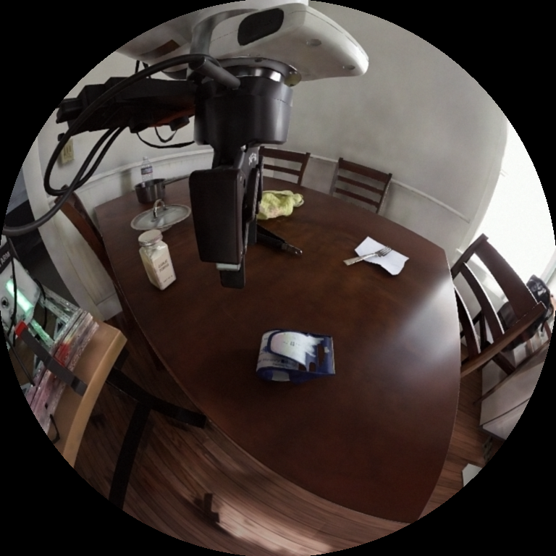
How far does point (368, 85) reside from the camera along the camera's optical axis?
77.6cm

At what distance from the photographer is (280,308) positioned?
0.323 meters

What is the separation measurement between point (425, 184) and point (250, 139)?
4.759 feet

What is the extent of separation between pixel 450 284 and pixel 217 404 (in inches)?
27.69

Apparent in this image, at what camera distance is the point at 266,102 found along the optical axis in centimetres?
8.5

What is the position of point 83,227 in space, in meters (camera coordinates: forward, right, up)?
(0.324, -0.537, 0.139)

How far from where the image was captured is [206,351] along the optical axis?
24.5cm

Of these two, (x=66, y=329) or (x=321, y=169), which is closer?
(x=66, y=329)

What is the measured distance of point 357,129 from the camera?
1.047 meters

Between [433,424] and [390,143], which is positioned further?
[390,143]

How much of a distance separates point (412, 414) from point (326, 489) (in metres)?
0.162

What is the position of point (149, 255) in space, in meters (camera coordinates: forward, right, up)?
(0.265, -0.210, 0.037)

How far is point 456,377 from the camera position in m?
0.220

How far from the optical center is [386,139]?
0.961m

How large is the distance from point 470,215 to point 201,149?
1.911 metres

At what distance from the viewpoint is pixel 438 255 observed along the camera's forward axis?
608 millimetres

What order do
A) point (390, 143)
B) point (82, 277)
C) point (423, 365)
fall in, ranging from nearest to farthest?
point (423, 365) < point (82, 277) < point (390, 143)
